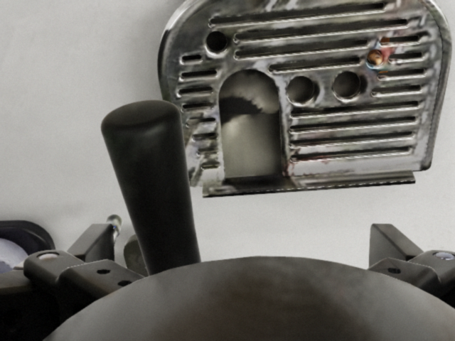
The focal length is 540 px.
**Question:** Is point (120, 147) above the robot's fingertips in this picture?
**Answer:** yes

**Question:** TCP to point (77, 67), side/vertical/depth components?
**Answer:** 4.5 inches to the left / 2.7 inches up / 8.6 inches forward

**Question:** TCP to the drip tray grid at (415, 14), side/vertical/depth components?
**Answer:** 4.4 inches to the right / 3.9 inches up / 6.1 inches forward

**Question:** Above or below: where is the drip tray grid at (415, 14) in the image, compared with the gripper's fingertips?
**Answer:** above

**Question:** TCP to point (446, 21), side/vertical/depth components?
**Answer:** 5.1 inches to the right / 3.7 inches up / 6.2 inches forward

